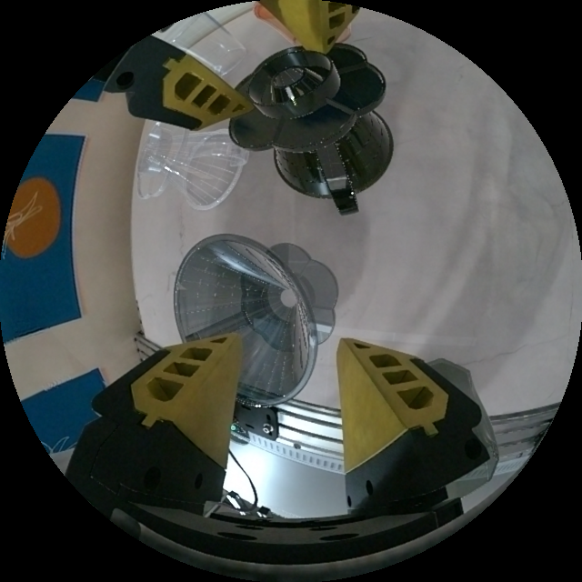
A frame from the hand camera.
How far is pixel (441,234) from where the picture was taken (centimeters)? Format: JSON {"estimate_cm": 11.9}
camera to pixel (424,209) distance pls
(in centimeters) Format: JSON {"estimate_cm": 12.1}
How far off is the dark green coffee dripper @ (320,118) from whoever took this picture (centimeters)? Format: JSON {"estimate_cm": 7.2}
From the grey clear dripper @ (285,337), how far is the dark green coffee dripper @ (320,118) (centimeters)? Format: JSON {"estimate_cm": 14.4}
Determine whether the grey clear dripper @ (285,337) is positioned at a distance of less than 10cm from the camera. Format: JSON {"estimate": false}
